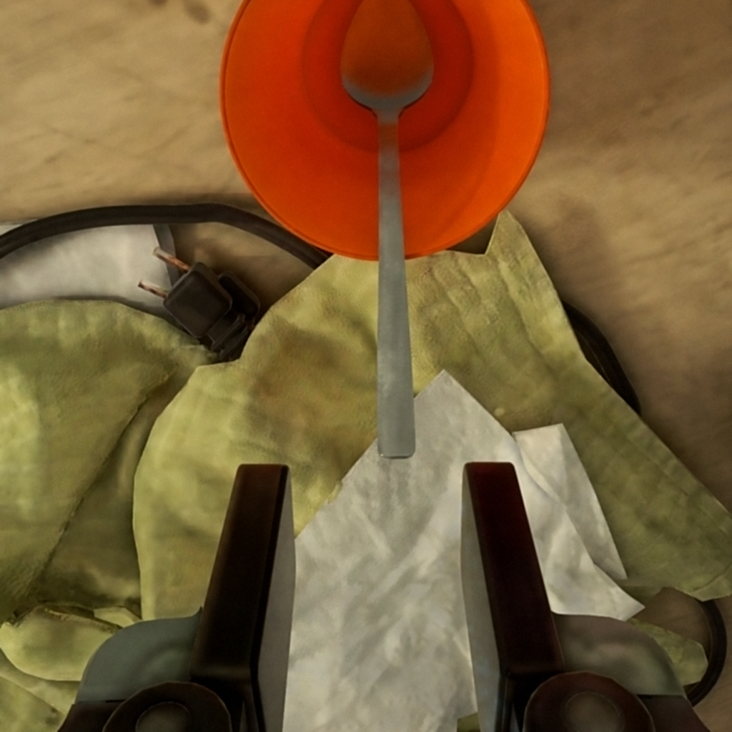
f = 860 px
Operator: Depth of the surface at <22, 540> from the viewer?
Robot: About 0.266 m
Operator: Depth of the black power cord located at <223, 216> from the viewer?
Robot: About 0.282 m
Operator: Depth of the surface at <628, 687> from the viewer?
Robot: About 0.088 m
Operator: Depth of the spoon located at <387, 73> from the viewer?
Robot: About 0.251 m
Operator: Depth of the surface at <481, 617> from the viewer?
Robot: About 0.101 m
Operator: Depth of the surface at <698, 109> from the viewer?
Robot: About 0.276 m
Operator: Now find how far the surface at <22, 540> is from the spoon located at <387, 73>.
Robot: About 0.180 m
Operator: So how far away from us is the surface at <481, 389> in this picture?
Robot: About 0.288 m
